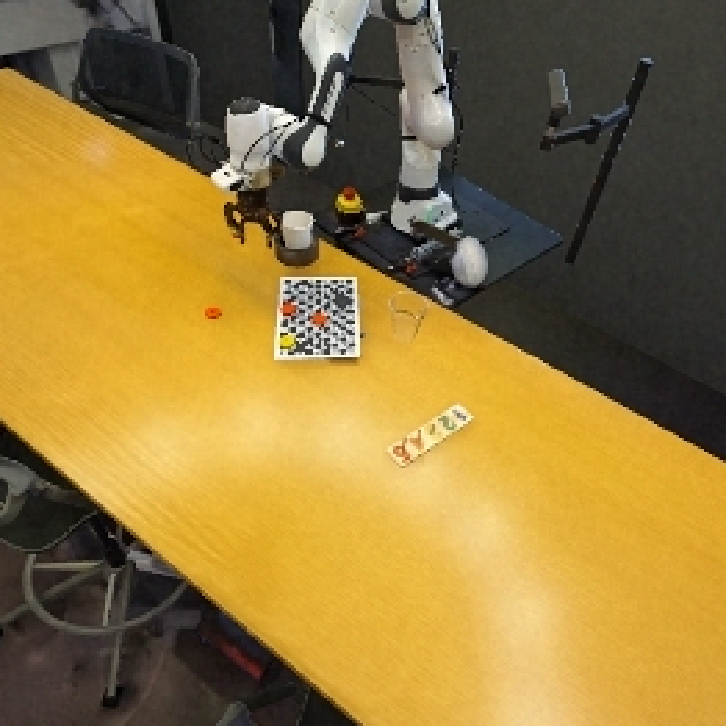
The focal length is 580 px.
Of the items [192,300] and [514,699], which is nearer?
[514,699]

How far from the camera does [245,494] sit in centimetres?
113.6

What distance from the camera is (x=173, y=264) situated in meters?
1.616

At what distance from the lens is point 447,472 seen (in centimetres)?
118.6

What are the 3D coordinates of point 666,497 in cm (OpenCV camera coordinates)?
(66.1, 29.3, 116.0)

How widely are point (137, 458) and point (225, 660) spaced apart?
100.4 centimetres

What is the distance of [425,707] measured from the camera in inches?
34.50

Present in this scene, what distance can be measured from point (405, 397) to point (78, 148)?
140.8cm

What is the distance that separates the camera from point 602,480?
1.184m

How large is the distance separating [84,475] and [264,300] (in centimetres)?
59.6

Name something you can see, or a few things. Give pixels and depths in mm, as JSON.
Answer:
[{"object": "checkered board", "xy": [311, 292], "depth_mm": 1548}, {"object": "white rounded gadget", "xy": [461, 261], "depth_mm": 1608}, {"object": "wooden number peg puzzle", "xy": [405, 450], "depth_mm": 1209}]

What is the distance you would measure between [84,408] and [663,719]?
122.3 cm

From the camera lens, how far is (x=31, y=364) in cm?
134.6

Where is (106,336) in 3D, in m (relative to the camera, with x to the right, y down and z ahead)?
(-0.566, -0.053, 1.416)

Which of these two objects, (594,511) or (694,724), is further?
(594,511)

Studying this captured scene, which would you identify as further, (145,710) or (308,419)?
(145,710)

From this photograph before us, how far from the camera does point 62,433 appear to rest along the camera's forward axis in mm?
1221

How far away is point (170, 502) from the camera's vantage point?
1.119 m
